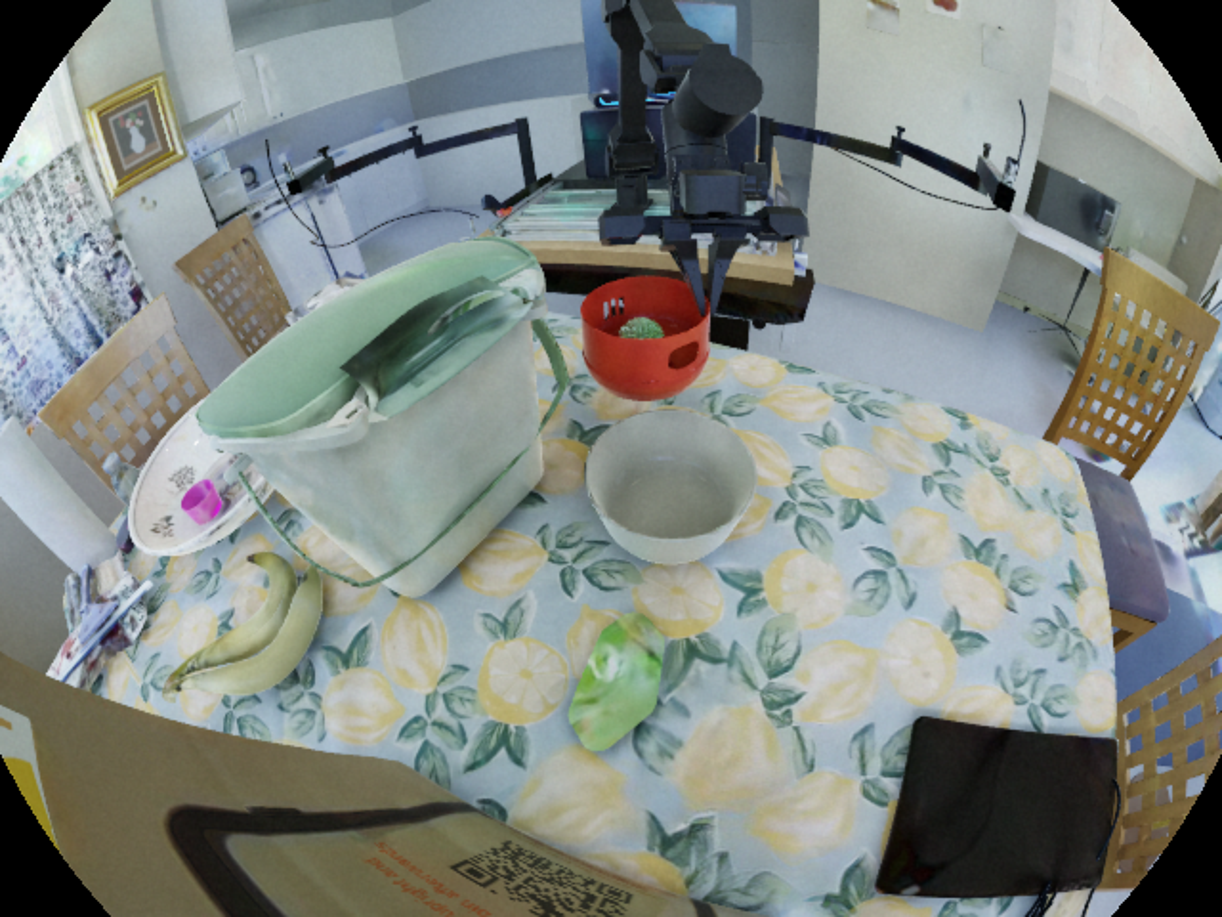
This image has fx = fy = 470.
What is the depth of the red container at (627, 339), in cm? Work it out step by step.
Physical size ≈ 11.0 cm
Opposite edges: (582, 339), (708, 339)
Apparent size = 708 − 582 = 126 px
Depth = focal length × physical size / apparent size = 470 × 11.0 / 126 = 41.0 cm
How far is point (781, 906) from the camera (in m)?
0.20
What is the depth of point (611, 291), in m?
0.45
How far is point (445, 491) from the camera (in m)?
0.35
